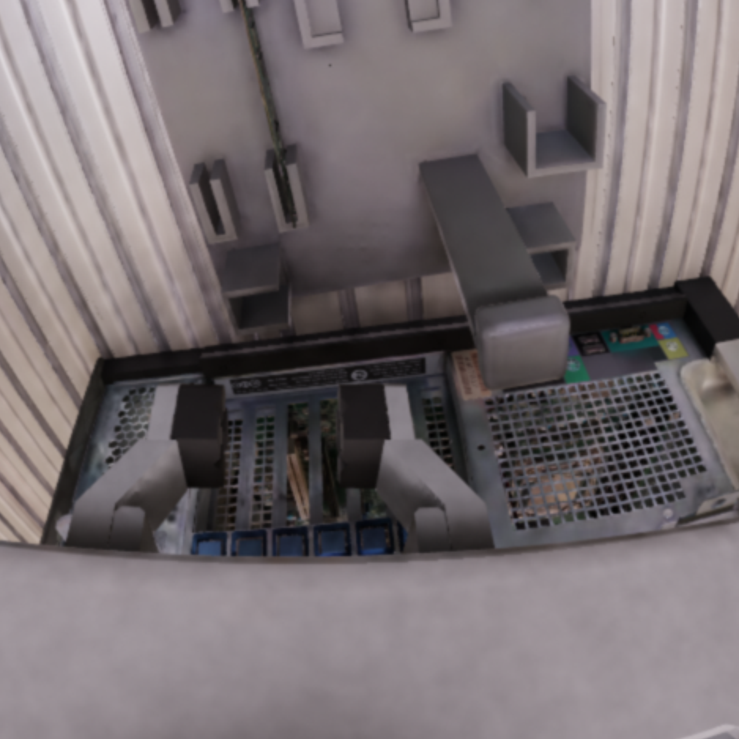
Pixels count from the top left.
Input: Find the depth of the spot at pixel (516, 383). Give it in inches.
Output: 8.5
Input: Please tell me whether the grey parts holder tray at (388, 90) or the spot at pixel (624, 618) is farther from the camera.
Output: grey parts holder tray at (388, 90)
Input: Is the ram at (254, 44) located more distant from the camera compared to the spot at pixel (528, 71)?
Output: no
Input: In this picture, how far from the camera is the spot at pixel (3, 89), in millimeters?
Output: 249
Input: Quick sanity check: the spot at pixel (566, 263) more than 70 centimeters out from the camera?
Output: no
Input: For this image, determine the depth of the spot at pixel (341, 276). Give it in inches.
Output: 13.7
